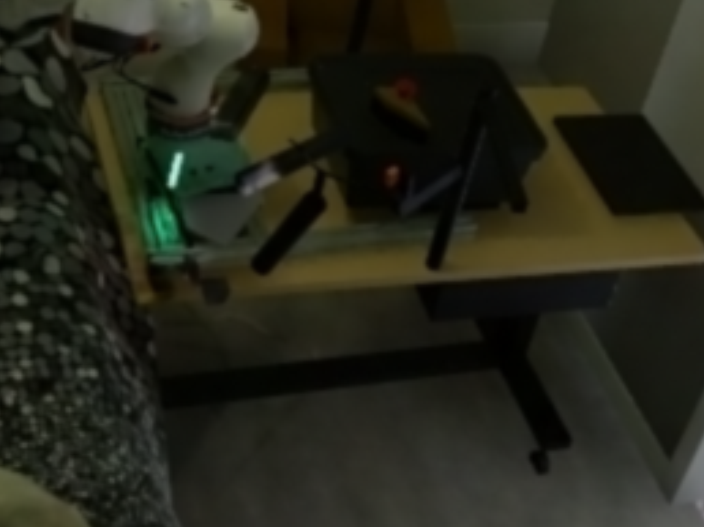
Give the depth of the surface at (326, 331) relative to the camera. 3.38 m.
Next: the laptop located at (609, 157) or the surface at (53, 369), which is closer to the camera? The surface at (53, 369).
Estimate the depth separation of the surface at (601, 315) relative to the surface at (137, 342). 0.94 m.
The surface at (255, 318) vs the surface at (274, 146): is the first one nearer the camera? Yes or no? No.
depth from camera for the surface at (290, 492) 2.99 m.
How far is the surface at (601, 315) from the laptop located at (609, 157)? 0.66 m.
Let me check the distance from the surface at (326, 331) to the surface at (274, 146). 0.81 m.
